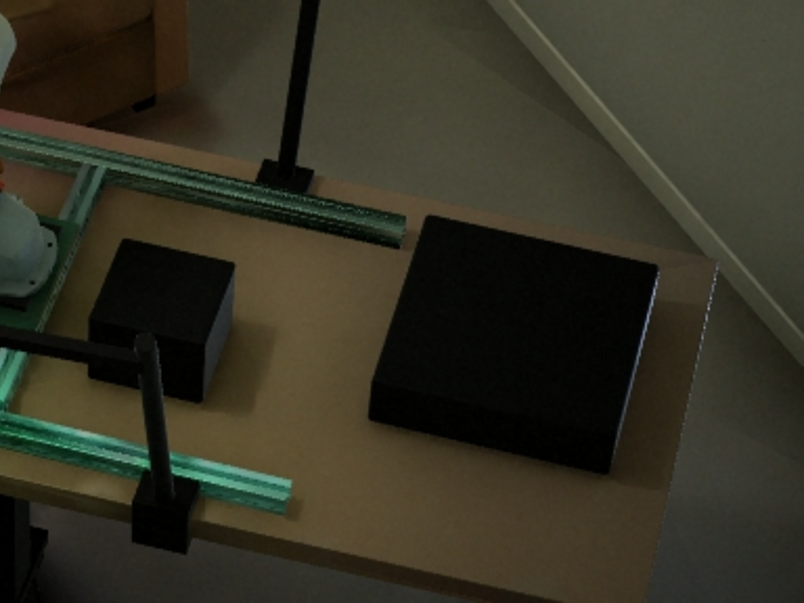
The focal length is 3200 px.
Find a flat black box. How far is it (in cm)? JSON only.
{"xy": [545, 384], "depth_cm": 446.8}
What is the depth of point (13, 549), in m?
5.037
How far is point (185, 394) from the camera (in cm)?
451.7
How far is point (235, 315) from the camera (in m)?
4.651
